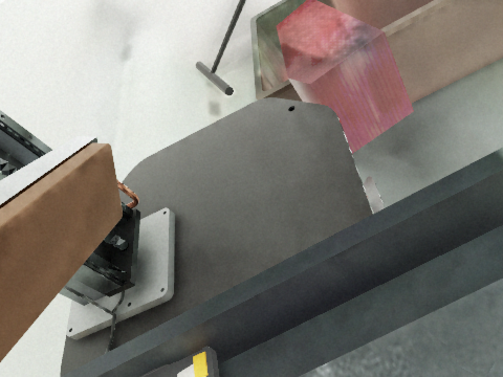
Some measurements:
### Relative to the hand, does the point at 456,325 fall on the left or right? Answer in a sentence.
To center on the point at 456,325, the arm must translate right.

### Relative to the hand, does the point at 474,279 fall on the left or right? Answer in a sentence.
To center on the point at 474,279, the arm must translate right.

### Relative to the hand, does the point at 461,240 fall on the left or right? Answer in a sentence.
To center on the point at 461,240, the arm must translate right.

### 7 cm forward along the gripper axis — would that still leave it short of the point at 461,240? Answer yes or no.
yes

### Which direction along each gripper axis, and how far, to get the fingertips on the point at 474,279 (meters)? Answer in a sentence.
Shift 0.078 m to the right, 0.102 m down and 0.117 m forward.

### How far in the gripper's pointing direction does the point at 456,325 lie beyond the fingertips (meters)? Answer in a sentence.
The remaining forward travel before the fingers are even with the point at 456,325 is 0.089 m.

